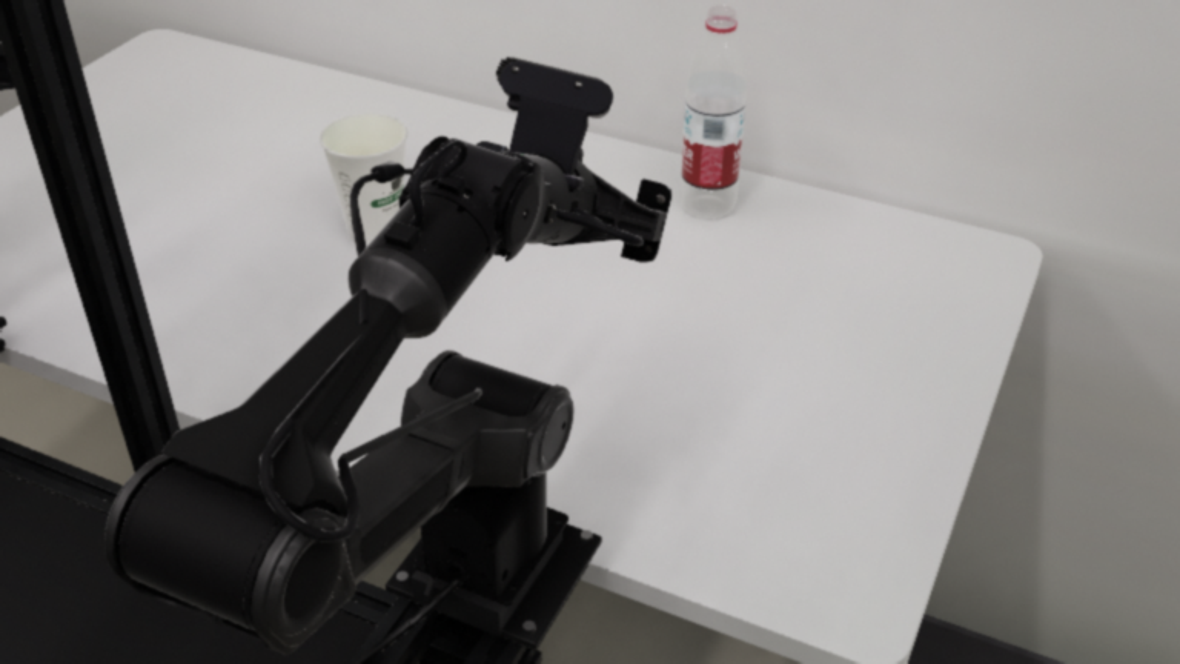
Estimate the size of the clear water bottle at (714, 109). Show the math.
True size ≈ 22.4 cm
Edge pixels: (708, 218), (721, 4)
Size in the image = √((721 − 708)² + (218 − 4)²) = 214 px
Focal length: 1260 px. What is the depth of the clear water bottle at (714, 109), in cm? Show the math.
Distance from the camera = focal length × true size ÷ size in the image = 1260 × 22.4 ÷ 214 = 131.9 cm
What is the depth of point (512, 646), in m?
0.887
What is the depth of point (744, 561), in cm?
98.2
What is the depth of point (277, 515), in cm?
56.9
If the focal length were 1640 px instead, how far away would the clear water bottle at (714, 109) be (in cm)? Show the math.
Distance from the camera = focal length × true size ÷ size in the image = 1640 × 22.4 ÷ 214 = 171.7 cm
